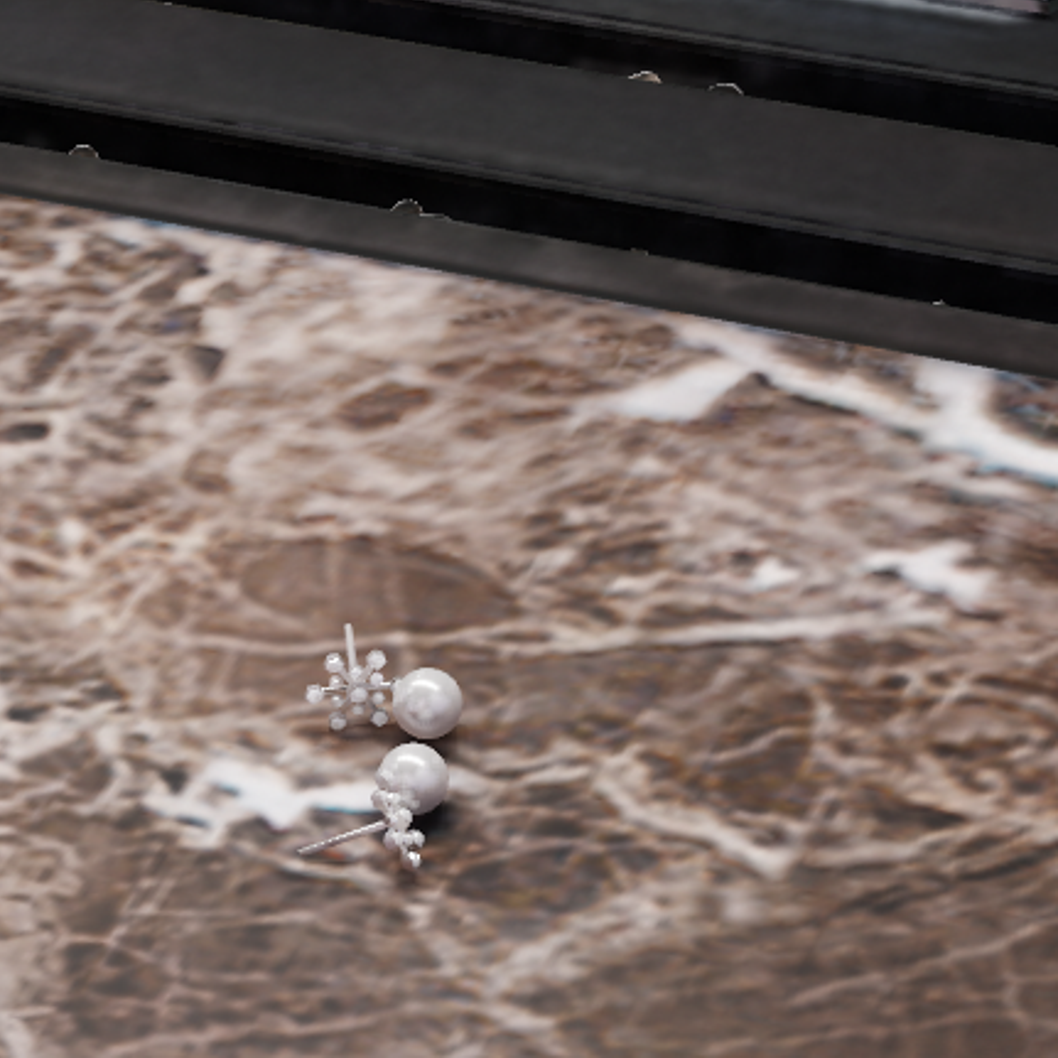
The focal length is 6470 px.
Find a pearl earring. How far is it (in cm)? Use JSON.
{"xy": [428, 705], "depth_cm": 65.2}
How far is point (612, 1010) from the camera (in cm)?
62.3
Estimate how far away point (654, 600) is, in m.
0.669
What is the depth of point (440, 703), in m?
0.652
